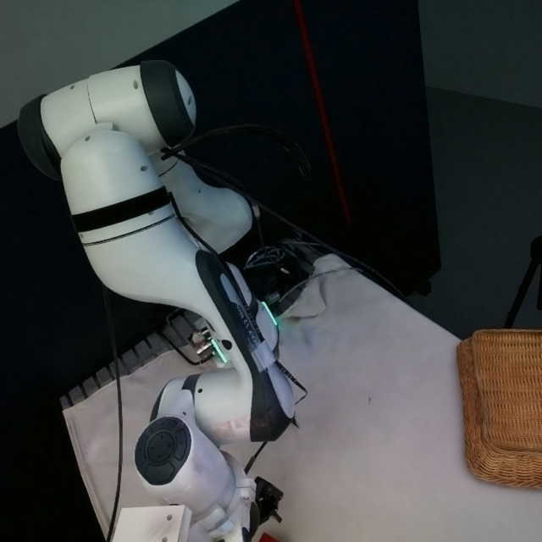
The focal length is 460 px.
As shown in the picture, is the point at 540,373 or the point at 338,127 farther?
the point at 338,127

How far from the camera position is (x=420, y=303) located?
6.594 feet

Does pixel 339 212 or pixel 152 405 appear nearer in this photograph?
pixel 152 405

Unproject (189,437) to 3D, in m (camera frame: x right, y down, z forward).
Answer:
(-0.089, 0.182, 0.505)

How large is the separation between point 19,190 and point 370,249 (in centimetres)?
116.0

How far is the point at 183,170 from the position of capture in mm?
730

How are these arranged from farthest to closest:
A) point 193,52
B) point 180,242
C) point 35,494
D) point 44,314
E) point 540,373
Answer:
point 35,494
point 44,314
point 193,52
point 540,373
point 180,242

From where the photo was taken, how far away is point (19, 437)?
4.039 feet

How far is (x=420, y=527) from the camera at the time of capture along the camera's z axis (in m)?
0.76

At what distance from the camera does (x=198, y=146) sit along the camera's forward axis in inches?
45.13

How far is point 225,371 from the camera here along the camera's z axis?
60.0cm

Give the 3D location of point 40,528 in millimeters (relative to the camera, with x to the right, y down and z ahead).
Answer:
(-691, 772, 1383)

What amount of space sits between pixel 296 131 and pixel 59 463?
3.849 feet

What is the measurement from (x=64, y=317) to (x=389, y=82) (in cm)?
113.7

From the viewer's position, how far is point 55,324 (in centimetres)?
114.6

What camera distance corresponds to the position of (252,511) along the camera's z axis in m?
0.62

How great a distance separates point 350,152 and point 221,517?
3.767 ft

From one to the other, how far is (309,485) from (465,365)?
380mm

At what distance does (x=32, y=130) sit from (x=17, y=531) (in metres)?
1.29

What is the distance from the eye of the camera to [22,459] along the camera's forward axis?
1260 mm

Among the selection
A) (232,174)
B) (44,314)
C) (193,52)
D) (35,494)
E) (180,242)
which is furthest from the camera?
(35,494)

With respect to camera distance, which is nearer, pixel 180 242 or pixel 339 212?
pixel 180 242

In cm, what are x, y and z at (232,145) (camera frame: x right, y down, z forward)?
(-10.0, -32.6, 119.6)
